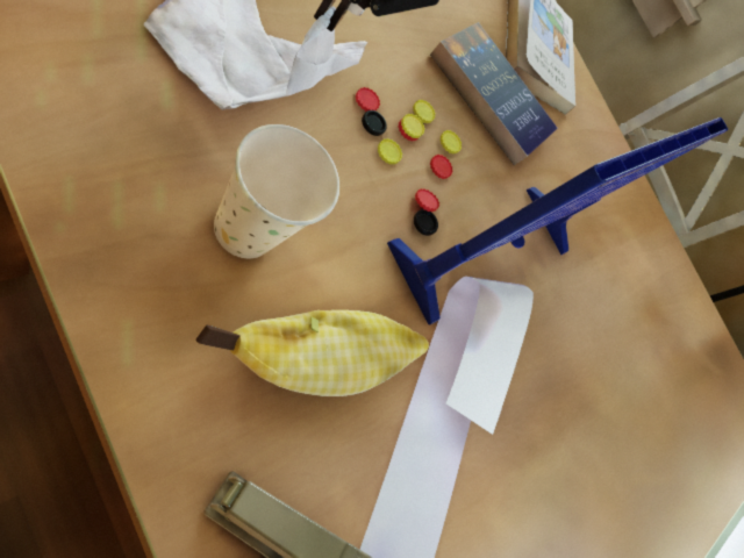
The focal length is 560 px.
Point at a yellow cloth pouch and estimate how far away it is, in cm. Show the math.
Pixel: (350, 342)
Edge pixels: (312, 311), (312, 394)
Apparent size = 394 - 311 = 83 px
Actual size ~ 7.3 cm
Depth = focal length * actual size / apparent size = 560 * 7.3 / 83 = 49.3 cm
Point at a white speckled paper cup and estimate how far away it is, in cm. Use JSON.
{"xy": [251, 221], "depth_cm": 44.1}
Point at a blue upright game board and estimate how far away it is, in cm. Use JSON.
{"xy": [513, 231], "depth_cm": 48.9}
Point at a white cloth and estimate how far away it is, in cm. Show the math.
Pixel: (237, 71)
Edge pixels: (168, 55), (362, 55)
Apparent size = 362 - 168 = 194 px
Actual size ~ 20.4 cm
Depth = focal length * actual size / apparent size = 560 * 20.4 / 194 = 58.9 cm
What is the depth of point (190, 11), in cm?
56.6
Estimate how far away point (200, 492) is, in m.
0.432
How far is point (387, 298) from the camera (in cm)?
58.4
